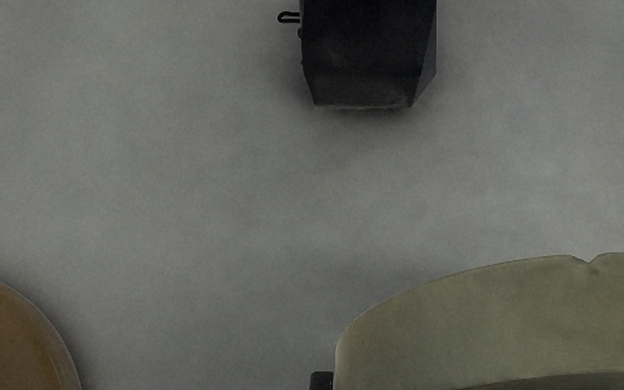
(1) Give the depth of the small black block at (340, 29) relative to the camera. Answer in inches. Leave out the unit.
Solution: 10.2
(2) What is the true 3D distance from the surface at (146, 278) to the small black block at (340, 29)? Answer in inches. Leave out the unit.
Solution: 5.0
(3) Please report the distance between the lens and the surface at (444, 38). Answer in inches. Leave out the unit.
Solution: 12.5
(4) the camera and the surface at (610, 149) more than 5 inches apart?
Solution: Yes
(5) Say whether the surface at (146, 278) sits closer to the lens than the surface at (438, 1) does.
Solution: Yes
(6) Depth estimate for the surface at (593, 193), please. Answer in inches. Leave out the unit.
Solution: 10.6
